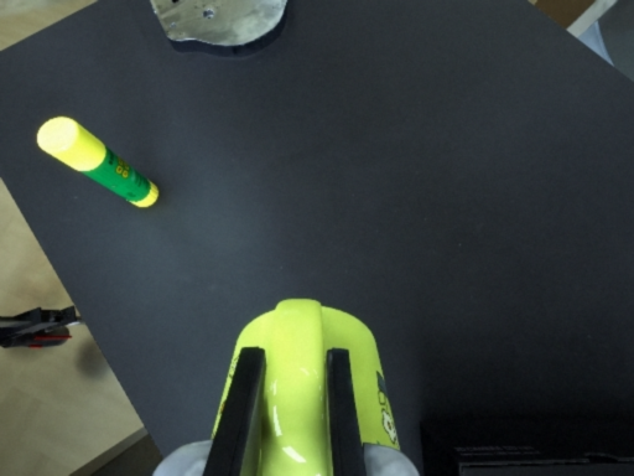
**I need the actual distance from the spot at <385, 181> to the black box at <467, 445>, not the on-screen one. Reply in plain English.**
Just about 252 millimetres.

**Does the black box at <467, 445> lie farther from the camera than the spot at <3, 445>?**
No

**Depth reading at the spot at <385, 409>? Reply in plain English.**
Estimated at 123 millimetres.

**The spot at <516, 371> is it farther from camera than the spot at <32, 339>?**
No

**The spot at <385, 181> is less than 690 millimetres from camera, true?**
Yes

